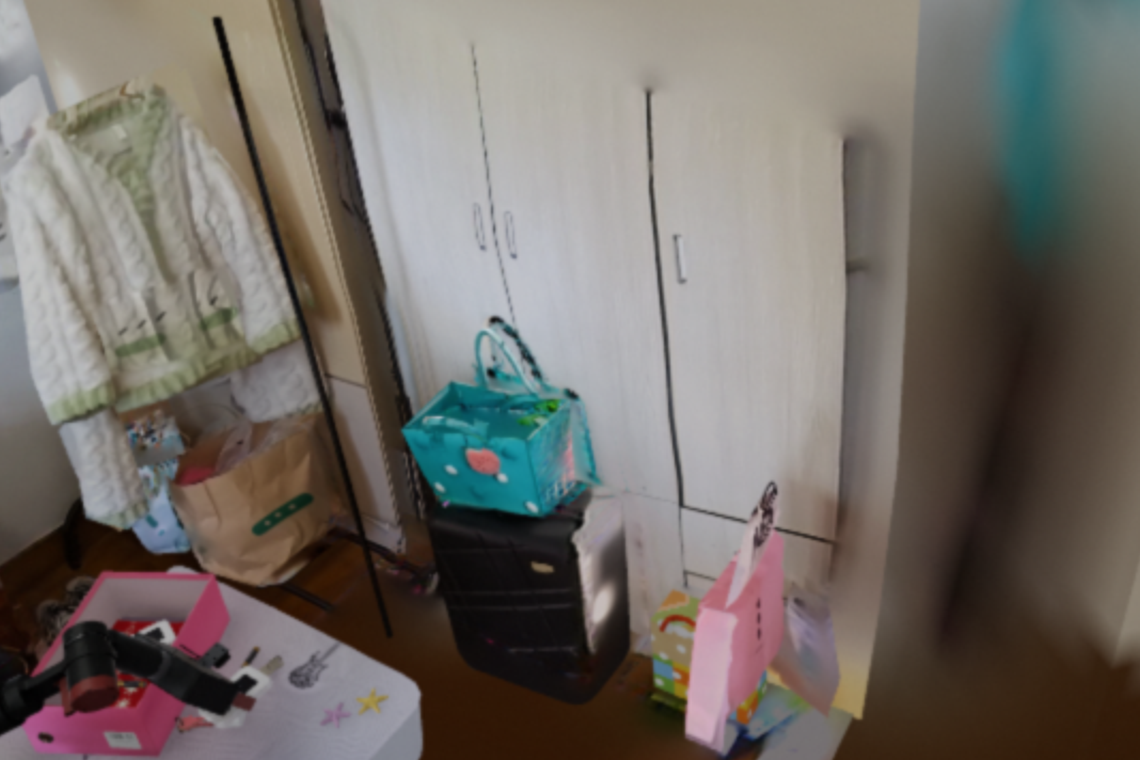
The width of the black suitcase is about 0.40 metres.
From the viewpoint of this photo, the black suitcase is 2.20 metres away.
